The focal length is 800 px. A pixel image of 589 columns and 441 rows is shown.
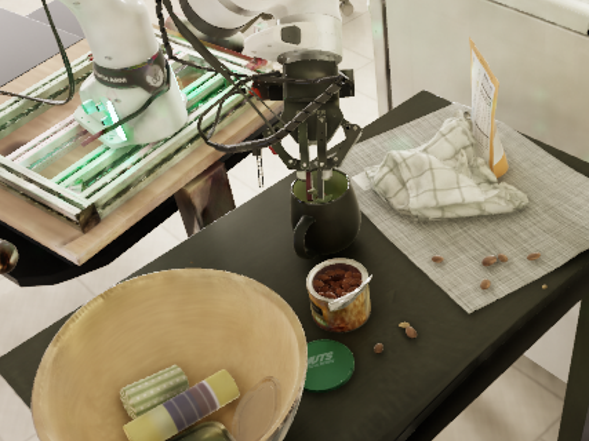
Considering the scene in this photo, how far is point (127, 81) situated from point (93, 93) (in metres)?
0.101

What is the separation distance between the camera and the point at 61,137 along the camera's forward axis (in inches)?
60.81

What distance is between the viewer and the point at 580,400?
5.043ft

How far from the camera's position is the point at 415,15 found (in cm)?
165.5

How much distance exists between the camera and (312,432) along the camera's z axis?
97.8 centimetres

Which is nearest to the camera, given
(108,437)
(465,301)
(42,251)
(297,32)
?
(108,437)

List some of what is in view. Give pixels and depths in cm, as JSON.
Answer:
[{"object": "yellow purple cylinder", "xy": [159, 422], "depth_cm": 94.3}, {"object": "checked white cloth", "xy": [455, 182], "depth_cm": 124.1}, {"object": "can", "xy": [355, 313], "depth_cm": 108.1}]

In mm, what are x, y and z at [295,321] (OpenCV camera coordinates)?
(2, 118, 918)

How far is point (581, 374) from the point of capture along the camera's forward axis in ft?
4.895

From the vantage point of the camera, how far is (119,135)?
1.470 meters

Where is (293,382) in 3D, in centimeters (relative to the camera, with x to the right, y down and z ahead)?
(-0.1, 18.9, 91.5)

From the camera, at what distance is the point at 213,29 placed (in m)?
1.115

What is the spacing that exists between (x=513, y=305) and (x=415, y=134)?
44.2 cm

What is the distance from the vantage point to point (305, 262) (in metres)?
1.220

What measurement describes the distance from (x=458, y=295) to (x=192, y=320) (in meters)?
0.375

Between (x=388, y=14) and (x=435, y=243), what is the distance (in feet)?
2.263

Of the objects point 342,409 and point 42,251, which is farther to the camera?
point 42,251

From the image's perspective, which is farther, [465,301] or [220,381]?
[465,301]
